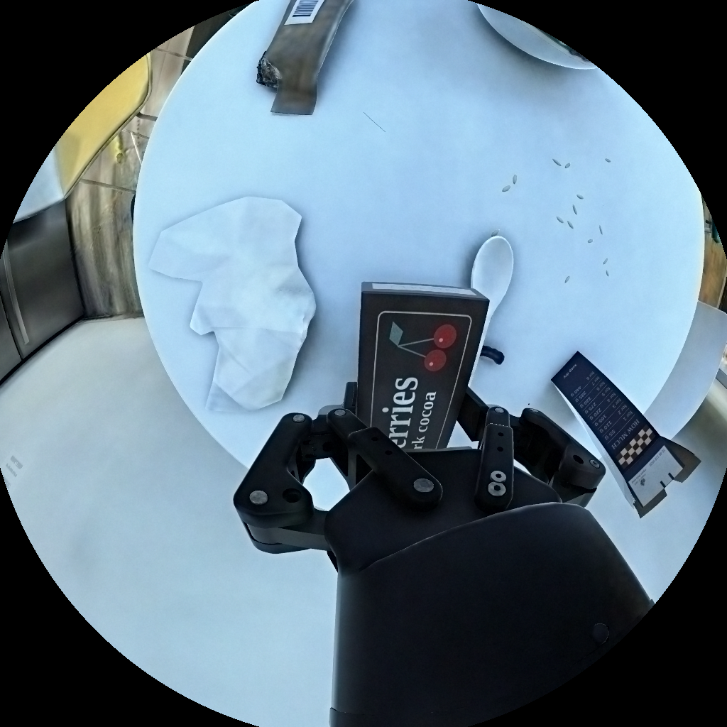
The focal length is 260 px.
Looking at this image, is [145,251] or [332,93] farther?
[145,251]

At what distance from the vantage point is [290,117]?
10.6cm

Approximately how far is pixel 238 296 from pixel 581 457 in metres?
0.21

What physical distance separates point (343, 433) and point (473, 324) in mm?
80

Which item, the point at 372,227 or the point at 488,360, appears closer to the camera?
the point at 372,227

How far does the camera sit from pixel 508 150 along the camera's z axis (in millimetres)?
115

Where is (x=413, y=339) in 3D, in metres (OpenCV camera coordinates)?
(0.024, -0.012, 0.124)

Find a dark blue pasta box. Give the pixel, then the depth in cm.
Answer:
(615, 425), 13.4 cm

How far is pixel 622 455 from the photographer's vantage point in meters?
0.12

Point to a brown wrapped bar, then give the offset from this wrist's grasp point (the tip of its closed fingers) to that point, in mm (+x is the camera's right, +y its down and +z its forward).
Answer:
(299, 84), offset (-65, -183, -84)

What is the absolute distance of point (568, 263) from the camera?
156 mm

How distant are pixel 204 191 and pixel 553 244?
0.842 ft

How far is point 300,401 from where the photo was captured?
22.0 cm

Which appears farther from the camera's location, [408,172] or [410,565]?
[408,172]

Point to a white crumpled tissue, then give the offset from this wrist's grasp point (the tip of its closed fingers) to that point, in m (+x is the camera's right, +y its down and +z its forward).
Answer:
(257, 372), offset (-0.105, -0.012, 0.010)

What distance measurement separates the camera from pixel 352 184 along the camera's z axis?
13.4cm

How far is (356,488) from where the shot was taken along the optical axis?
7.8cm

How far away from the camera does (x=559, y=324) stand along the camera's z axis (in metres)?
0.19

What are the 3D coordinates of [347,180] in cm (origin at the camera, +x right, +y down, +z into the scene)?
(-1.0, -11.2, 13.2)

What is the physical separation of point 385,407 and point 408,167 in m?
0.15
